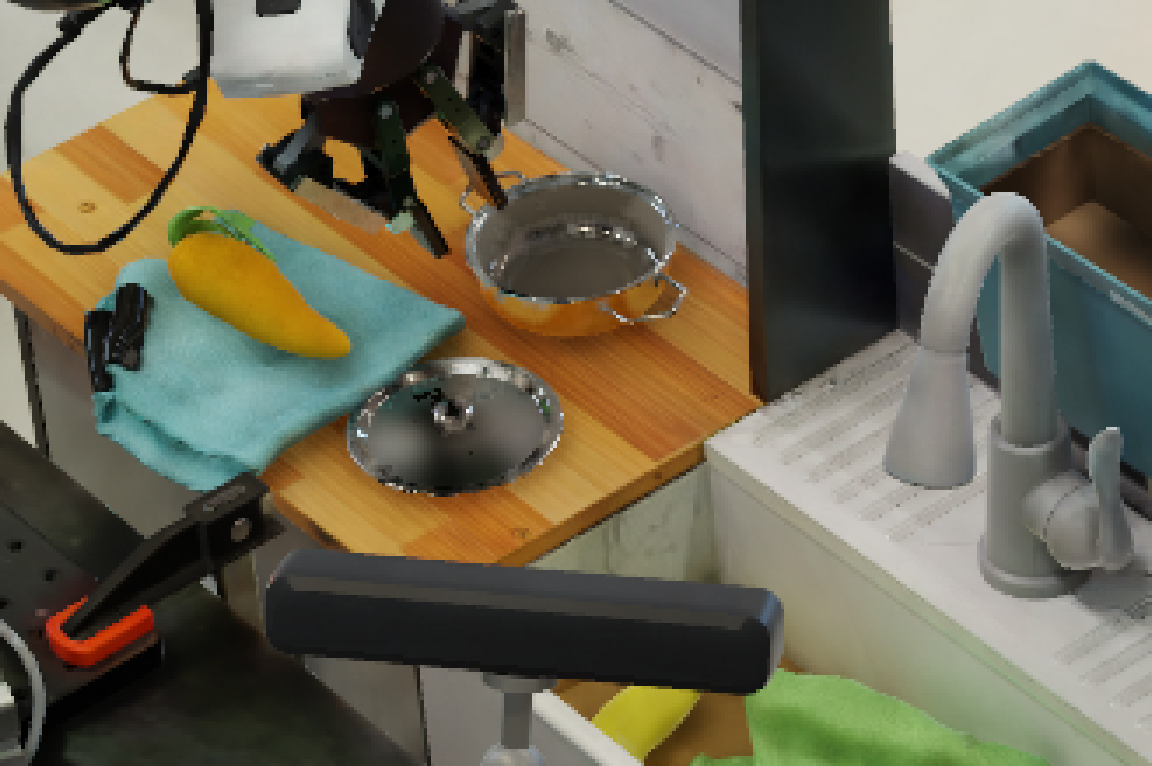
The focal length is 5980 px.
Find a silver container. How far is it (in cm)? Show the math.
Pixel: (561, 225)
Edges: (465, 253), (672, 253)
Apparent span = 672 - 465 = 207 px
Real span: about 9.8 cm
Distance = focal length * real span / apparent span = 5980 * 9.8 / 207 = 283.1 cm
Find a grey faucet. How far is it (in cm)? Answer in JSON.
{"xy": [926, 459], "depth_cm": 243.4}
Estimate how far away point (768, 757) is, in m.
2.60
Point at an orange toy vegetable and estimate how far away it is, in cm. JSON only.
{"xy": [232, 264], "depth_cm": 277.1}
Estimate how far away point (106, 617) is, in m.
2.40
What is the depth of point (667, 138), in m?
2.78
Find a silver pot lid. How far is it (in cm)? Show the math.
Pixel: (509, 435)
Edges: (346, 426), (562, 426)
Apparent span = 562 - 346 = 216 px
Real span: about 9.9 cm
Distance = focal length * real span / apparent span = 5980 * 9.9 / 216 = 274.1 cm
